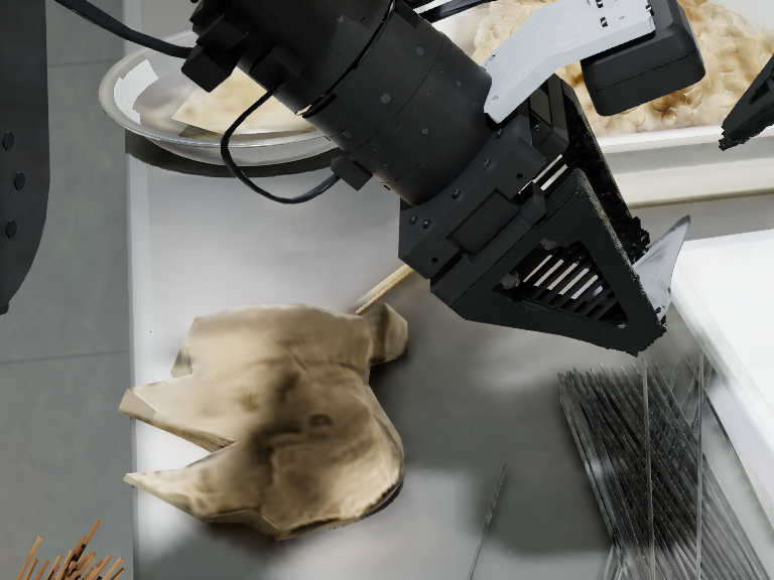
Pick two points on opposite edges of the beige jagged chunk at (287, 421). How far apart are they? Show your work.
Actual size: about 12.7 cm
Edge pixels: (147, 423), (389, 420)
Size in the image = sqrt((389 - 147)^2 + (423 - 420)^2) = 242 px
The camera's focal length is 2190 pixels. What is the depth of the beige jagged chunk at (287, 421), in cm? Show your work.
Distance = focal length * actual size / size in the image = 2190 * 12.7 / 242 = 114.9 cm
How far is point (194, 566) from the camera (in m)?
1.023
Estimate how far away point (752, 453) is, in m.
1.079
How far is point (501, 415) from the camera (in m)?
1.123
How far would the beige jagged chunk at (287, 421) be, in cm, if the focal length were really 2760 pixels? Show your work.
Distance = focal length * actual size / size in the image = 2760 * 12.7 / 242 = 144.8 cm
